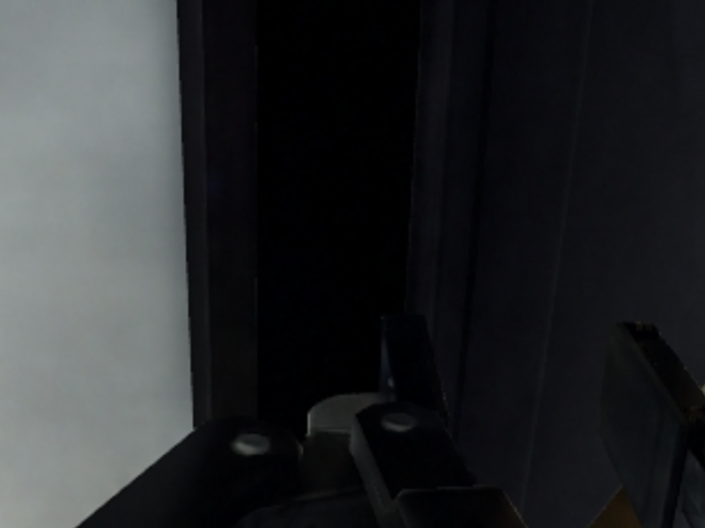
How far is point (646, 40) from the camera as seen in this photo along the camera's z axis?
289 mm

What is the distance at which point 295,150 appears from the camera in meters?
0.627

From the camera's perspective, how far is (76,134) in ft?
0.567

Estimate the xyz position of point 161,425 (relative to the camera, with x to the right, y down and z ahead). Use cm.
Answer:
(-4.0, 3.4, 20.8)

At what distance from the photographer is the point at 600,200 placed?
288 mm

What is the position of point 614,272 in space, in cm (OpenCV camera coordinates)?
(8.3, 0.3, 31.5)

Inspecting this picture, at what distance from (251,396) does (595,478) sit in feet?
0.596

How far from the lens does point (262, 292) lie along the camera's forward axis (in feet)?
1.876

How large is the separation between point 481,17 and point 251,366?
0.294ft

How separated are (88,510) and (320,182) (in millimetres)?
440

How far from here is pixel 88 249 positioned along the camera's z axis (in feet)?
0.593

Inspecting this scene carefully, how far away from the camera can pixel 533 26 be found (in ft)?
0.704

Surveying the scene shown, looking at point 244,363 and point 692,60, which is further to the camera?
point 692,60

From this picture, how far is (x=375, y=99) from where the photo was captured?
58.1 cm

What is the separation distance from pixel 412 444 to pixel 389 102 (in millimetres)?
472

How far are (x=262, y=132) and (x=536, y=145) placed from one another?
426mm

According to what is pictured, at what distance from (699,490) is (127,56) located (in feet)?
0.392

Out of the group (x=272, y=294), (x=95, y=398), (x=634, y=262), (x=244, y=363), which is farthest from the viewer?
(x=272, y=294)

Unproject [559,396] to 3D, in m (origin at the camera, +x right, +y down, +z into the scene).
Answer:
(0.063, 0.040, 0.299)

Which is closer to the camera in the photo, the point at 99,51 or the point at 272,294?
the point at 99,51

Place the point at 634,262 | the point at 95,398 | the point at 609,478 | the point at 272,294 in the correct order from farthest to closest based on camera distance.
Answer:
the point at 272,294
the point at 609,478
the point at 634,262
the point at 95,398

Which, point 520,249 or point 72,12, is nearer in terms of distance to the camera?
point 72,12

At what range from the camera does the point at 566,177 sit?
0.811 feet
